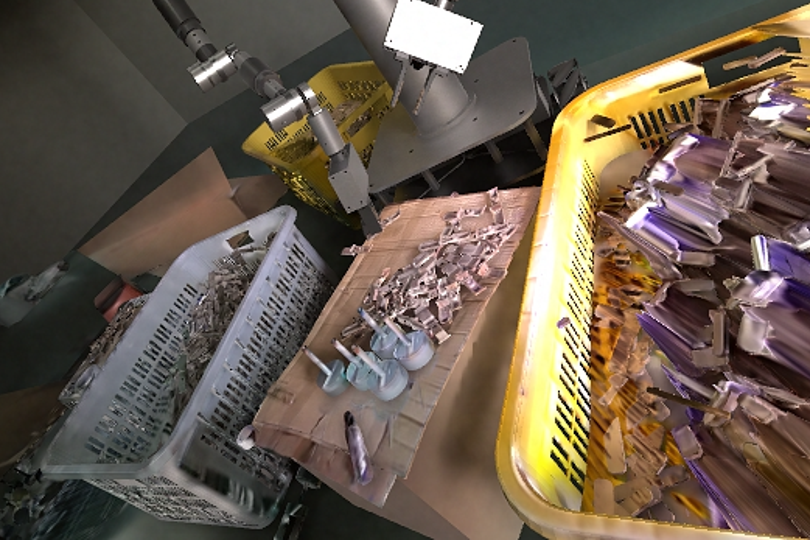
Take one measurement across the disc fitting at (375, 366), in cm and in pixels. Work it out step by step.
Real size ≈ 10.1 cm
Edge pixels: (353, 344), (400, 392)
Size in pixels = √((400 - 353)² + (392 - 344)²) = 67 px
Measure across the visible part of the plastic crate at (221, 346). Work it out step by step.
Real size ≈ 86.8 cm
Edge pixels: (150, 513), (259, 214)
Size in pixels = √((259 - 150)² + (513 - 214)²) = 318 px
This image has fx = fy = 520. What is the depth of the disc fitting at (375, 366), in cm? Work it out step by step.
Distance = focal length × real size / size in pixels = 520 × 10.1 / 67 = 78.4 cm
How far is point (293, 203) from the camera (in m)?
2.55
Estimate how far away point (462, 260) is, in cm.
88.5
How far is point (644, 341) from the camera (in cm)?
77.4
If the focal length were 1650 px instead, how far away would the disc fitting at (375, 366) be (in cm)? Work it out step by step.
Distance = focal length × real size / size in pixels = 1650 × 10.1 / 67 = 248.7 cm
